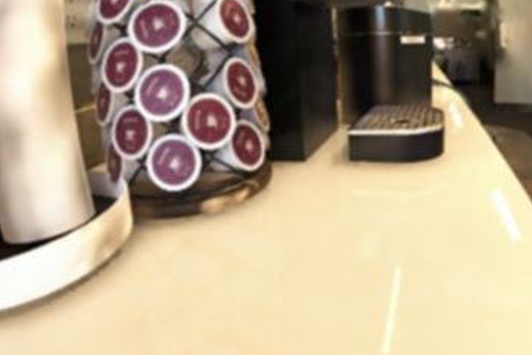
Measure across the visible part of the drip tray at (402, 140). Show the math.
Actual span ≈ 12.3 cm
Edges: (347, 133), (443, 133)
Span in pixels = 443 - 347 = 96 px
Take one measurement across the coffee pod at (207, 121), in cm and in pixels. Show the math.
Actual span ≈ 5.0 cm
Edges: (207, 93), (207, 148)
Span in pixels = 148 - 93 = 55 px
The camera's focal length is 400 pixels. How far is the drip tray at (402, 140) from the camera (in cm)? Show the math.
Distance = focal length · actual span / span in pixels = 400 · 12.3 / 96 = 51.2 cm
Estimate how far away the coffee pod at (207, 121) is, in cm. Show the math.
Distance = focal length · actual span / span in pixels = 400 · 5.0 / 55 = 36.4 cm
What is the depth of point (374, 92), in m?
0.69
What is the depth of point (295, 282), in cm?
25.4
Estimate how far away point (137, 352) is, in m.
0.19
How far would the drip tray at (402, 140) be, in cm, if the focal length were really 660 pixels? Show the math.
Distance = focal length · actual span / span in pixels = 660 · 12.3 / 96 = 84.6 cm
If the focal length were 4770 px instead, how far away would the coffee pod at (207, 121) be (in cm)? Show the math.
Distance = focal length · actual span / span in pixels = 4770 · 5.0 / 55 = 433.6 cm
